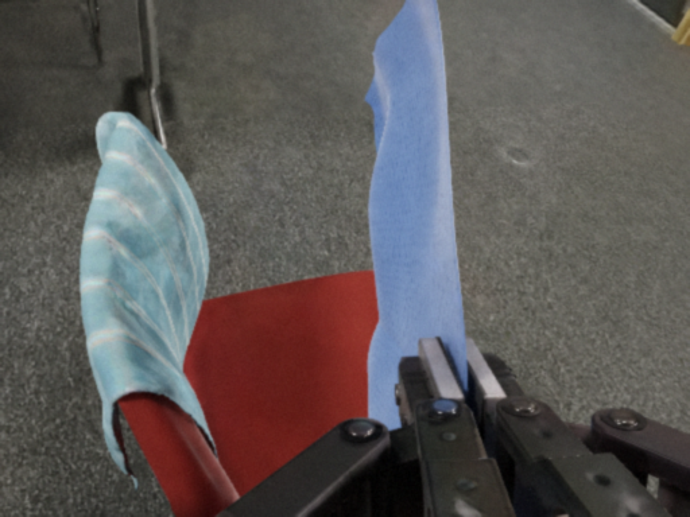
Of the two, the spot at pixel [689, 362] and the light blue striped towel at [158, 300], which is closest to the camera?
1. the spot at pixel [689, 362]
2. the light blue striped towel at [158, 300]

2.

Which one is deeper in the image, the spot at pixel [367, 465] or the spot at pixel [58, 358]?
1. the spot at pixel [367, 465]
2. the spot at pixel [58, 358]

2.

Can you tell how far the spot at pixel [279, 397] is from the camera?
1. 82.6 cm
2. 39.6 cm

1.

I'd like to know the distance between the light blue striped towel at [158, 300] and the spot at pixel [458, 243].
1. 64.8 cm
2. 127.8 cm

2.

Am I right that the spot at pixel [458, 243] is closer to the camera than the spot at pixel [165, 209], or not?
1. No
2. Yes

1.

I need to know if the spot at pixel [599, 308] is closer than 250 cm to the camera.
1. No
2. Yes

2.

